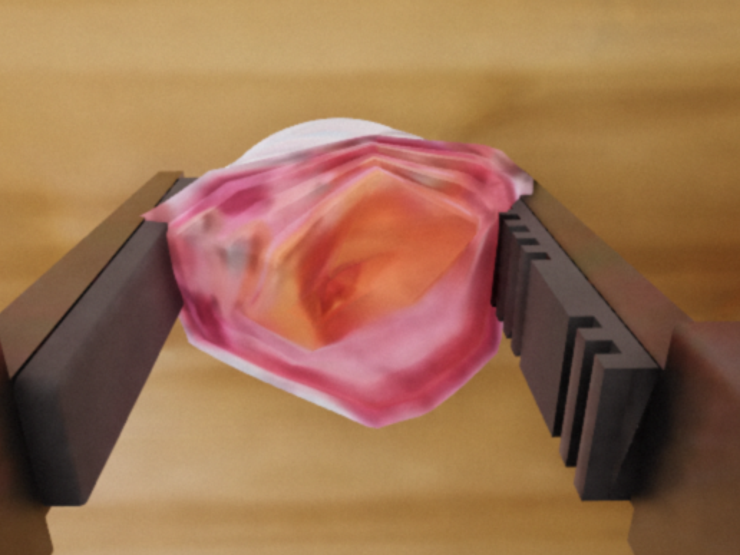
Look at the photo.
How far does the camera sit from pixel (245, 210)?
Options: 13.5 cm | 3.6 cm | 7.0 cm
7.0 cm
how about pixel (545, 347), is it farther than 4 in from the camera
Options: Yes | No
No
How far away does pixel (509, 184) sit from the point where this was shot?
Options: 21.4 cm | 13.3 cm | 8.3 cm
8.3 cm
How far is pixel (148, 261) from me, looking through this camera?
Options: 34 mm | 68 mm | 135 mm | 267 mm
68 mm
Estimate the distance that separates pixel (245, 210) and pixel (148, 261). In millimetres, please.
11 mm.
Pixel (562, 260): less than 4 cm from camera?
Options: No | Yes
No
